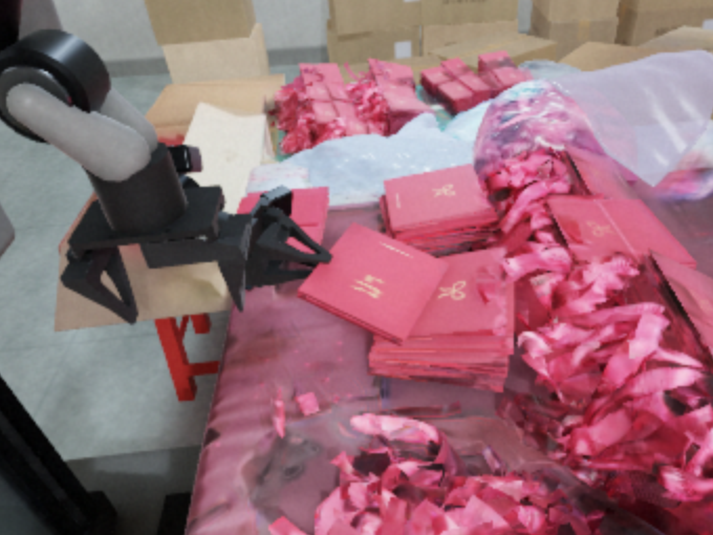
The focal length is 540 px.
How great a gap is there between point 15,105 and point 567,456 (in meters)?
0.514

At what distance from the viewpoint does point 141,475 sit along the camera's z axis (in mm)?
1173

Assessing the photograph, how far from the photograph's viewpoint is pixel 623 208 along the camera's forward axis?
2.246ft

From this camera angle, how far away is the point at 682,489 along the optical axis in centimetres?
39.3

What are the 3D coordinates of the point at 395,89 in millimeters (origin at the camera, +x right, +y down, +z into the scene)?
(130, -581, 1777)

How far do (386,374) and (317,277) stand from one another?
0.455 ft

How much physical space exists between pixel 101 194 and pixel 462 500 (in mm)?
373

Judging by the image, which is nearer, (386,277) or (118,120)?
(118,120)

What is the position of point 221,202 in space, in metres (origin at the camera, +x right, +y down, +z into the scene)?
(-0.104, -0.050, 0.425)

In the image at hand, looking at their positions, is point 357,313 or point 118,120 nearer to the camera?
point 118,120

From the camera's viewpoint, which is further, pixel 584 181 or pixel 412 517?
pixel 584 181

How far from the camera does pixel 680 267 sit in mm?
581

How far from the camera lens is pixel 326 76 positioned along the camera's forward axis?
6.396 ft

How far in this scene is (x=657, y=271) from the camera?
567 millimetres

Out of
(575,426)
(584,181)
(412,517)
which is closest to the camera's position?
(412,517)

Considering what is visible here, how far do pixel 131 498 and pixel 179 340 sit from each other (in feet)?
1.490

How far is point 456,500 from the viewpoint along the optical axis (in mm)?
458

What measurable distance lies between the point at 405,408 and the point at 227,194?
736 millimetres

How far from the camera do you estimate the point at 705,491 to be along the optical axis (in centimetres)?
37.6

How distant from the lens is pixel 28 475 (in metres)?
0.843

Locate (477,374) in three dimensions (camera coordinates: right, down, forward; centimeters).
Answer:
(13.2, 11.6, 57.9)

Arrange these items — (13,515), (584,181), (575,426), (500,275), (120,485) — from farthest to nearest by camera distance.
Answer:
(120,485) → (13,515) → (584,181) → (500,275) → (575,426)

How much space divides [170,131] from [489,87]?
1.021 metres
